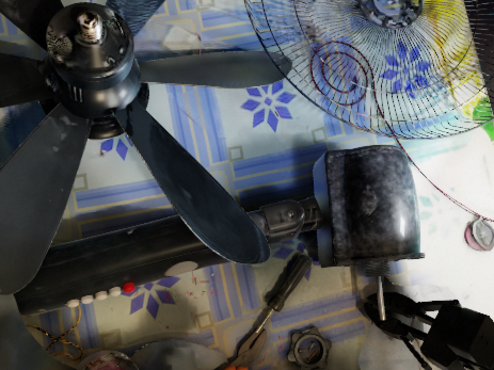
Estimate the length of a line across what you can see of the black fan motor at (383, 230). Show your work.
Physical size ~ 14.0 cm
Edge pixels: (318, 240), (420, 226)
Apparent size = sqrt((420 - 318)**2 + (240 - 226)**2) = 103 px
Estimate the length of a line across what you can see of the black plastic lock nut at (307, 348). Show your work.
Physical size ~ 7.4 cm
Edge pixels: (291, 332), (326, 367)
Apparent size = sqrt((326 - 291)**2 + (367 - 332)**2) = 49 px
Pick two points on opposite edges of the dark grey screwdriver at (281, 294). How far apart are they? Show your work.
Physical size ~ 13.4 cm
Edge pixels: (256, 332), (307, 256)
Apparent size = sqrt((307 - 256)**2 + (332 - 256)**2) = 92 px
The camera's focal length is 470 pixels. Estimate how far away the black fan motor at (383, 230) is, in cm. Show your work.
Distance from the camera = focal length * physical size / apparent size = 470 * 14.0 / 103 = 63.9 cm
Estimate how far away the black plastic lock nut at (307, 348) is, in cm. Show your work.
Distance from the camera = focal length * physical size / apparent size = 470 * 7.4 / 49 = 71.0 cm
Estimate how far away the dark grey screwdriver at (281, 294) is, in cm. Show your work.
Distance from the camera = focal length * physical size / apparent size = 470 * 13.4 / 92 = 68.5 cm
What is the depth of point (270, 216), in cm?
64.4
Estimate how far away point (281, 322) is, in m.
0.713
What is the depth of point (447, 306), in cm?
62.8
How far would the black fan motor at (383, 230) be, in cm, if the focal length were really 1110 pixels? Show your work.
Distance from the camera = focal length * physical size / apparent size = 1110 * 14.0 / 103 = 150.9 cm
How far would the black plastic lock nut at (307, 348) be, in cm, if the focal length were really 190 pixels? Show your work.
Distance from the camera = focal length * physical size / apparent size = 190 * 7.4 / 49 = 28.7 cm
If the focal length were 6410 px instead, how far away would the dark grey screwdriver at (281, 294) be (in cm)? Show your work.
Distance from the camera = focal length * physical size / apparent size = 6410 * 13.4 / 92 = 933.6 cm
